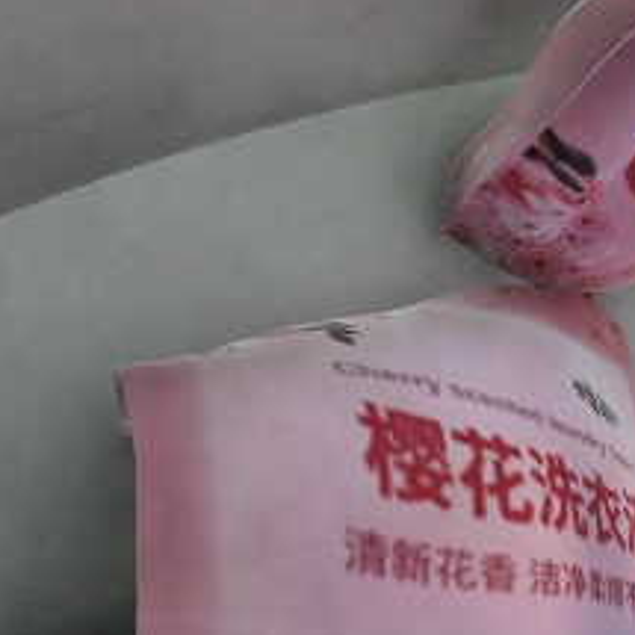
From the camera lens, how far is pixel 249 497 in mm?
79

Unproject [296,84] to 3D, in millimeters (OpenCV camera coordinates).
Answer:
(-5, -53, 164)

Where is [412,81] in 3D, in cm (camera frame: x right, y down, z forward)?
(2.4, -6.2, 18.9)

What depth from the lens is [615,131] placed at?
5.09 inches

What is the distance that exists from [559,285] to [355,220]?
0.054 metres

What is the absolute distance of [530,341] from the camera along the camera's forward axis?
0.466ft

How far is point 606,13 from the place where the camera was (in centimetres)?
11.6

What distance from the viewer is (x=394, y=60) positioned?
0.570 ft

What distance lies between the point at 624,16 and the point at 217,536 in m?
0.103

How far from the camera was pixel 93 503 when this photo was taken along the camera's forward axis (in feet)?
0.435

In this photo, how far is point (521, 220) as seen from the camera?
160 mm

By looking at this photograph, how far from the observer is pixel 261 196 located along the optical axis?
0.168 m

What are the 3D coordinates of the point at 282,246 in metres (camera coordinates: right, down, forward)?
(-0.008, -0.016, 0.165)

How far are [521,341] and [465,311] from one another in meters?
0.012

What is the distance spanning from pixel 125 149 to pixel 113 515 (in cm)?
7.5

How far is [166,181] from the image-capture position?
6.41 inches

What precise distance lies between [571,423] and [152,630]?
0.085 metres

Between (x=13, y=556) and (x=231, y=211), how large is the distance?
85 millimetres
